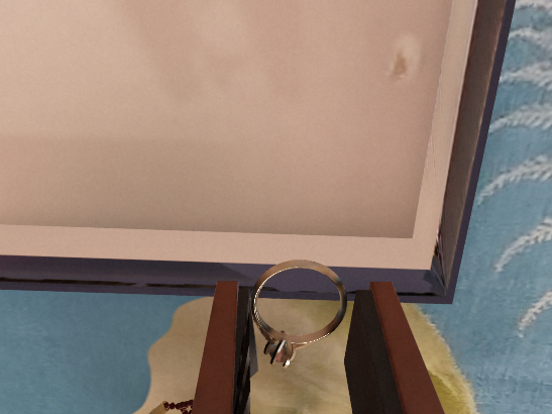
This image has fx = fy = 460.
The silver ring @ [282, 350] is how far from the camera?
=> 10.0 centimetres.
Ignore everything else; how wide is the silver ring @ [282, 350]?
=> 2.1 centimetres.
